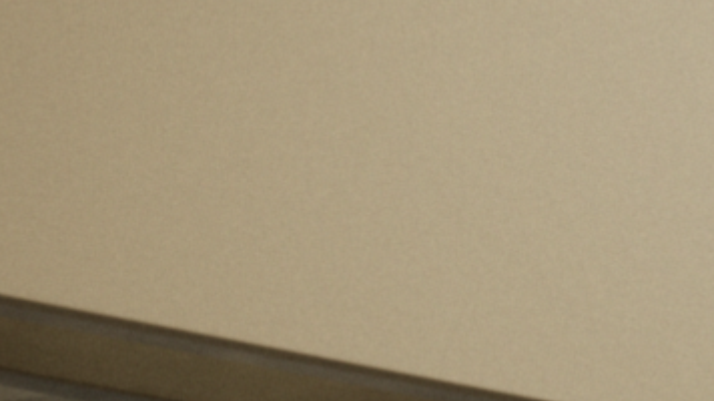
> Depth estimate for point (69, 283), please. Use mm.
roughly 309 mm
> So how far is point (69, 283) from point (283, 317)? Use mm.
roughly 46 mm
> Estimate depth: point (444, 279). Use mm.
roughly 318 mm
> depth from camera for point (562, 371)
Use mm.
roughly 315 mm
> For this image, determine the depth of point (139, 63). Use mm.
roughly 323 mm
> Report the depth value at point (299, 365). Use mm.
roughly 430 mm
